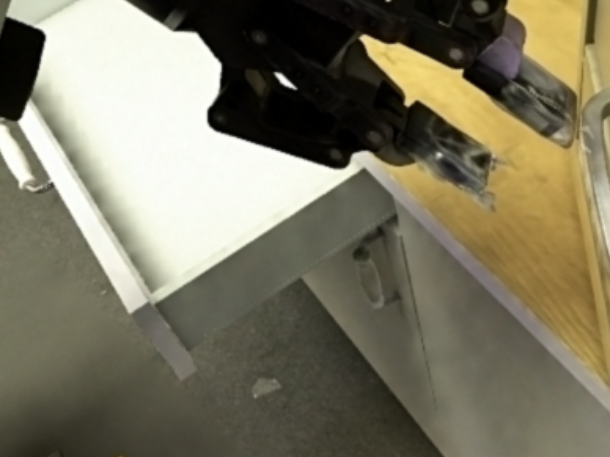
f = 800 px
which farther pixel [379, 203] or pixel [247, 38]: pixel [379, 203]
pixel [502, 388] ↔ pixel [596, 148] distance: 497 millimeters
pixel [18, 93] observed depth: 233 millimeters
